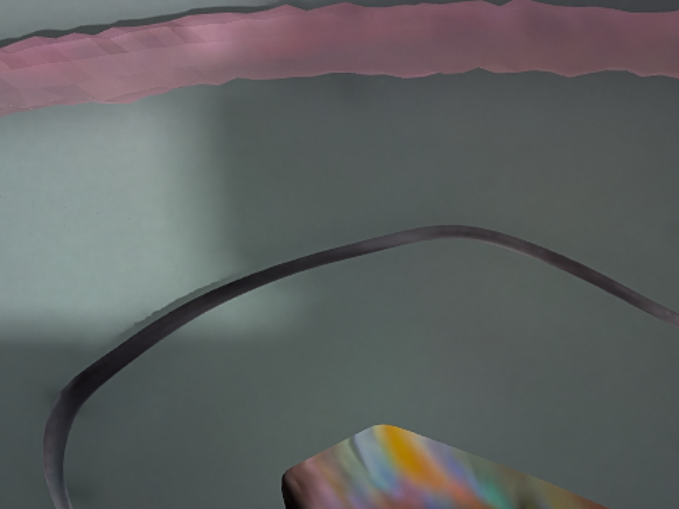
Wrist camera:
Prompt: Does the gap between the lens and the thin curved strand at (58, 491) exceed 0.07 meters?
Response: Yes.

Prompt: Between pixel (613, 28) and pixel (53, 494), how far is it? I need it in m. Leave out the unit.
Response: 0.107

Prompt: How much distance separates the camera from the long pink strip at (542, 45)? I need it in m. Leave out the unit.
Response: 0.108

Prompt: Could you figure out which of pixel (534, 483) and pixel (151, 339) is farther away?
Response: pixel (151, 339)

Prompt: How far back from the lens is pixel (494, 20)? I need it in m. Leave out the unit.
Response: 0.108

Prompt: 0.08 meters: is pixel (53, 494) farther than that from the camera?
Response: Yes.

